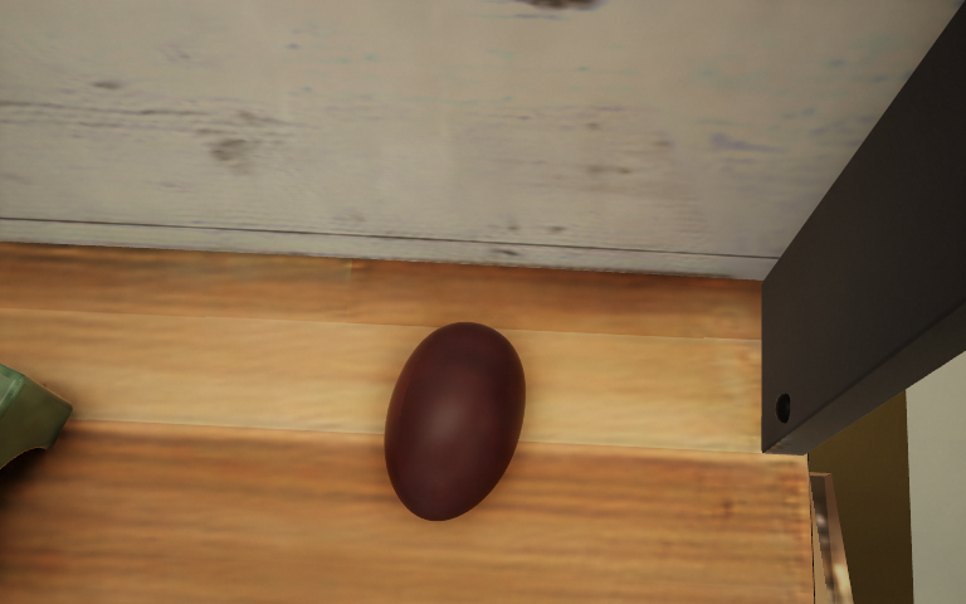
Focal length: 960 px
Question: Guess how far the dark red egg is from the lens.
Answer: 0.219 metres

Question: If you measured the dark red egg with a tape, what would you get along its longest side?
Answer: 0.048 metres

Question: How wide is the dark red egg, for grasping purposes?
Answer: 0.032 metres

